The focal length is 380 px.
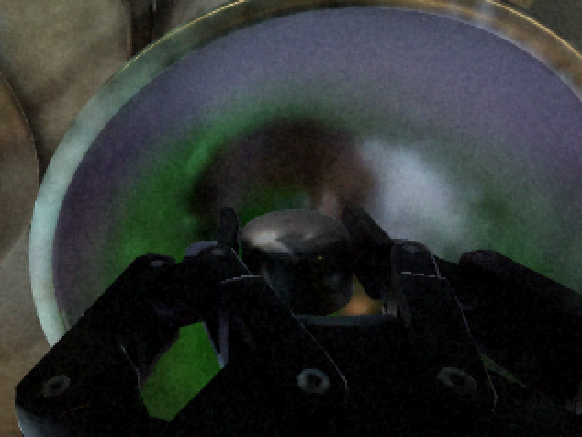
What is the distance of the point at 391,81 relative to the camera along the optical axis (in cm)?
15.9

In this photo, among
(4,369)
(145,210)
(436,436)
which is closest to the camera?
(436,436)

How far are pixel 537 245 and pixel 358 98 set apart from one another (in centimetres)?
8.8

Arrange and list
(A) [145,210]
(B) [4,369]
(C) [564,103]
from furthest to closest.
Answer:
(B) [4,369]
(A) [145,210]
(C) [564,103]

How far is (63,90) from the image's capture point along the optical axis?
0.157 m

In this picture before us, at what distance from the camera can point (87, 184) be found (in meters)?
0.121

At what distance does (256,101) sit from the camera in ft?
0.549

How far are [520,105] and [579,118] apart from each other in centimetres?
1.7

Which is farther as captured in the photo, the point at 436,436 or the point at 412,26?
the point at 412,26

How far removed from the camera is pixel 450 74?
14.3 centimetres

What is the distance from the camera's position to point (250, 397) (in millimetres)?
74

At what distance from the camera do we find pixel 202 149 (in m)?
0.177

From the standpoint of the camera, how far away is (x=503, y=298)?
134 mm

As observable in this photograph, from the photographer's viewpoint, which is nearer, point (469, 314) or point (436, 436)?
point (436, 436)

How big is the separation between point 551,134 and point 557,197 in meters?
0.026

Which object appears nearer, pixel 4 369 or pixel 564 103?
pixel 564 103

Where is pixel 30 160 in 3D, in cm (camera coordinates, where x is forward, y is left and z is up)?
(15.4, 12.2, 2.7)

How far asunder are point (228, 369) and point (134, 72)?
7.5cm

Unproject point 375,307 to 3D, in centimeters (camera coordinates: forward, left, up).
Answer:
(22.1, -3.8, -4.5)

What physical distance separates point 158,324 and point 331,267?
6.2cm

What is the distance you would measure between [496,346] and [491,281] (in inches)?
0.79

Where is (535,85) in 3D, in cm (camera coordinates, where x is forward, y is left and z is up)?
(12.6, -6.7, 4.0)

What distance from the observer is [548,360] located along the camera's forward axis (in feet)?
0.389
